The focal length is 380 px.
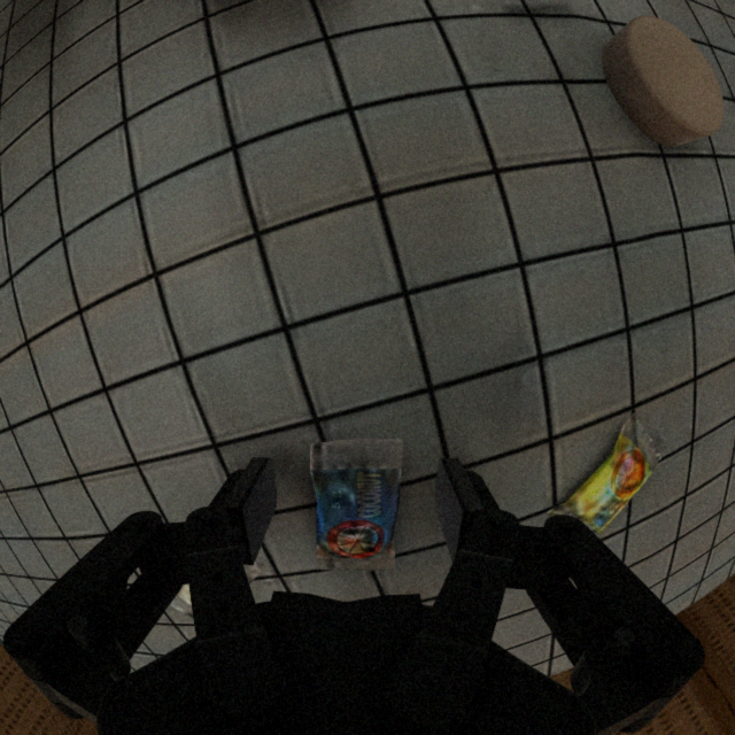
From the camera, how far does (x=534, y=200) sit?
12.9cm

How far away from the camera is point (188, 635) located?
7.27 inches

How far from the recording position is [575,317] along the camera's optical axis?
0.140 m

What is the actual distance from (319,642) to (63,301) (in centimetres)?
17.7

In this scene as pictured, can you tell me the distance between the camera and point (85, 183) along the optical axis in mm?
124

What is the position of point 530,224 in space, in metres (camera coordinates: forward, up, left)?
(0.131, 0.056, -0.063)

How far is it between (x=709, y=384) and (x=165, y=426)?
0.276m

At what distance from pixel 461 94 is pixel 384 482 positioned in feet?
0.526

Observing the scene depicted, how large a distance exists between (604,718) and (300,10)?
235mm

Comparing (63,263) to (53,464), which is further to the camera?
(53,464)

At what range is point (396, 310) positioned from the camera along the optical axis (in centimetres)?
13.9

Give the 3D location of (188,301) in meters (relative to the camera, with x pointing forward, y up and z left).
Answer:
(0.138, 0.026, 0.071)

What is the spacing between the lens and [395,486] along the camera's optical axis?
150mm

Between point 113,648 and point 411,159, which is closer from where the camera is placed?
point 113,648

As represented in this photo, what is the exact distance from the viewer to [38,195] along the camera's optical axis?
124mm

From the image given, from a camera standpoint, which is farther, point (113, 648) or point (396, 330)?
point (396, 330)

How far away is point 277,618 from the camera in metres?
0.060
